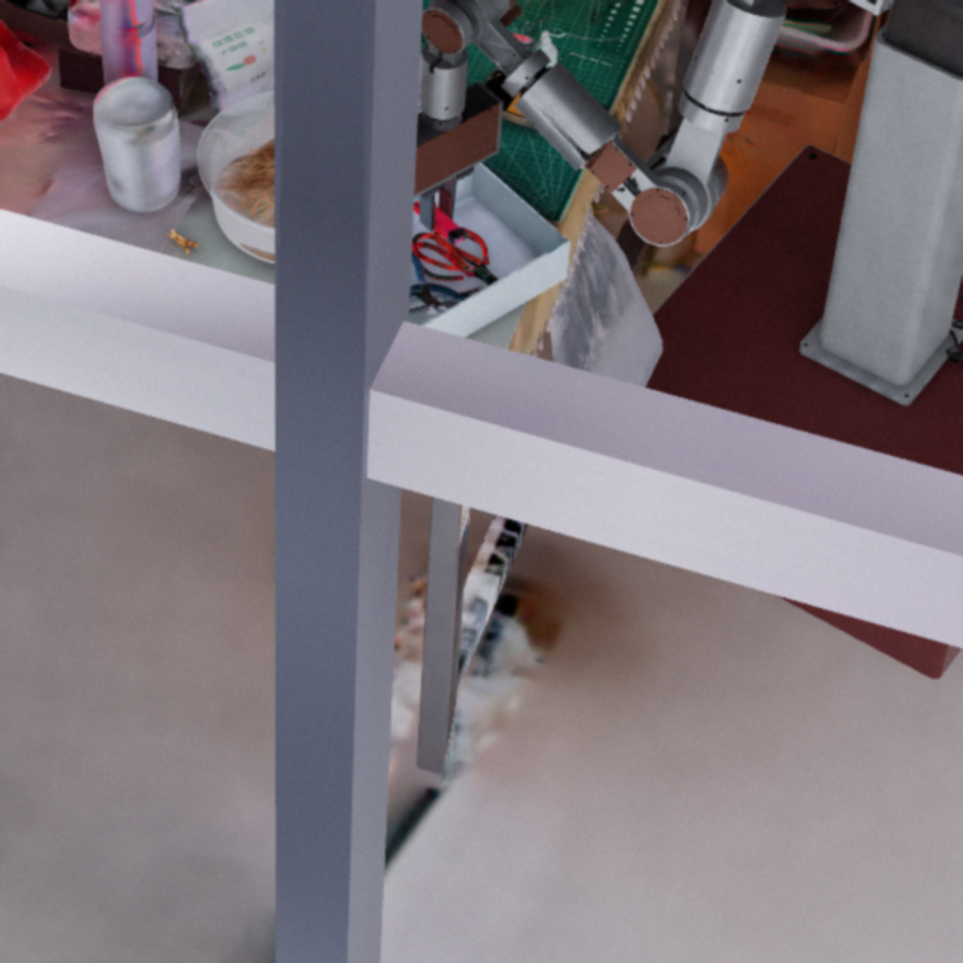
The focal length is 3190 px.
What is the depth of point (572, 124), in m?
3.613
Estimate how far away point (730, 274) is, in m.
4.530
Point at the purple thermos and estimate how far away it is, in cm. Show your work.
Pixel: (119, 44)
Edge pixels: (100, 45), (156, 43)
Apparent size = sqrt((156 - 100)^2 + (45 - 43)^2) = 56 px
Real size ≈ 6.8 cm
Distance = focal length * real size / apparent size = 3190 * 6.8 / 56 = 387.4 cm
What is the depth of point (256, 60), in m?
4.033
